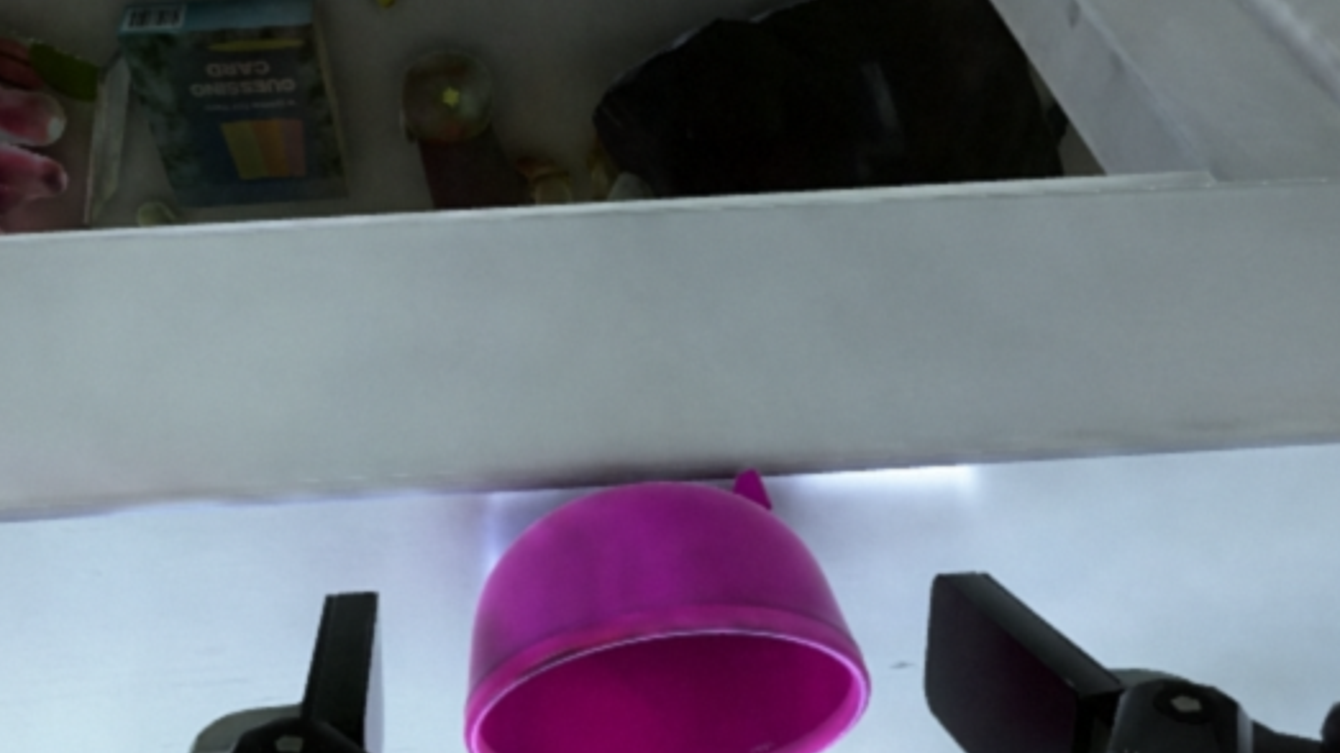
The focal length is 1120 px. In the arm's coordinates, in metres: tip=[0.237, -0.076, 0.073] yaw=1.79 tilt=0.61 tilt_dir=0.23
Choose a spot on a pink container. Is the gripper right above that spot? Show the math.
Pink container: at (644, 695)
Going straight down, the gripper lands at: (635, 553)
Error right in the picture ≈ 0.003 m
Error up in the picture ≈ -0.027 m
Picture right, in the arm's axes = (cos(yaw), sin(yaw)) = (cos(1.79), sin(1.79)) = (-0.217, 0.976)
Picture up, in the arm's axes = (-sin(yaw), cos(yaw)) = (-0.976, -0.217)
Move = error right · picture right + error up · picture up = 0.003 · (-0.217, 0.976) + (-0.027) · (-0.976, -0.217) = (0.026, 0.009) m
Target = tip + move = (0.237, -0.076) + (0.026, 0.009) = (0.263, -0.067) m
Length of the move = √(0.026² + 0.009²) = 0.028 m
Lined up (within 0.02 m)? 0.028 ≥ 0.02, so no
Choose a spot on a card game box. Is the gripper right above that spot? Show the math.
Card game box: at (201, 70)
Going straight down, the gripper lands at: (635, 553)
Error right in the picture ≈ -0.132 m
Error up in the picture ≈ -0.147 m (as if seen from straight overhead; perspective puts the point's pixel above the landing spot)
Picture right, in the arm's axes = (cos(yaw), sin(yaw)) = (cos(1.79), sin(1.79)) = (-0.217, 0.976)
Picture up, in the arm's axes = (-sin(yaw), cos(yaw)) = (-0.976, -0.217)
Move = error right · picture right + error up · picture up = -0.132 · (-0.217, 0.976) + (-0.147) · (-0.976, -0.217) = (0.172, -0.097) m
Target = tip + move = (0.237, -0.076) + (0.172, -0.097) = (0.409, -0.173) m
Length of the move = √(0.172² + (-0.097)²) = 0.197 m
Lined up (within 0.02 m)? 0.197 ≥ 0.02, so no
